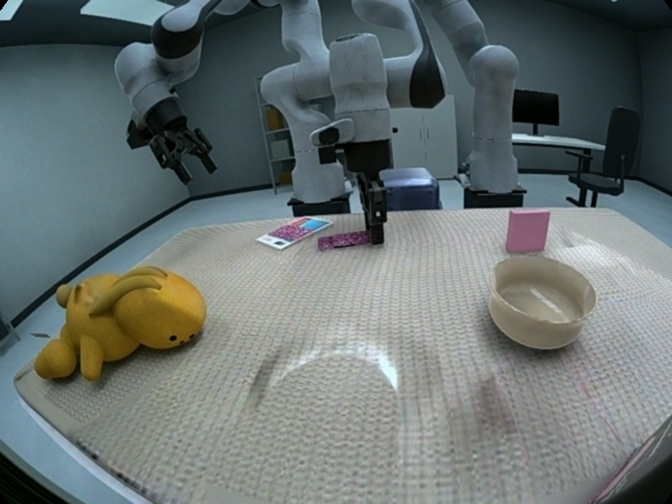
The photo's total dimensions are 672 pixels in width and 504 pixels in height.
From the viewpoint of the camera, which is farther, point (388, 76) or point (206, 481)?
point (388, 76)

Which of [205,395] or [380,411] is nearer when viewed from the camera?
[380,411]

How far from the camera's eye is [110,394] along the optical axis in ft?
0.732

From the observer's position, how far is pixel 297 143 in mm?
707

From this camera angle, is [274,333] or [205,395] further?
[274,333]

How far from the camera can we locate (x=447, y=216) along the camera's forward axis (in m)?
0.555

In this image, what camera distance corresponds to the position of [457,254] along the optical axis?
412 millimetres

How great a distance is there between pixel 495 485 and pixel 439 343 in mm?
151

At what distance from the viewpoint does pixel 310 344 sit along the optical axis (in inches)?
11.29

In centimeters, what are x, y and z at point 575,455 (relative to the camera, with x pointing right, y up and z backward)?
(17.7, -15.0, -11.7)

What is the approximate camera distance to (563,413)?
15.3 centimetres

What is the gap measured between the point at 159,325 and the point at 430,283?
1.076 ft

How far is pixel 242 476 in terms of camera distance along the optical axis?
0.157 m

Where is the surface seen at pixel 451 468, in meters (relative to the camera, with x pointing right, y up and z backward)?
(0.080, -0.150, -0.146)

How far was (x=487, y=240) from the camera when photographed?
0.439 m

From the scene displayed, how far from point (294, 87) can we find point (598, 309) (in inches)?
29.88

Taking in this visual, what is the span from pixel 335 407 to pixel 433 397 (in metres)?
0.082
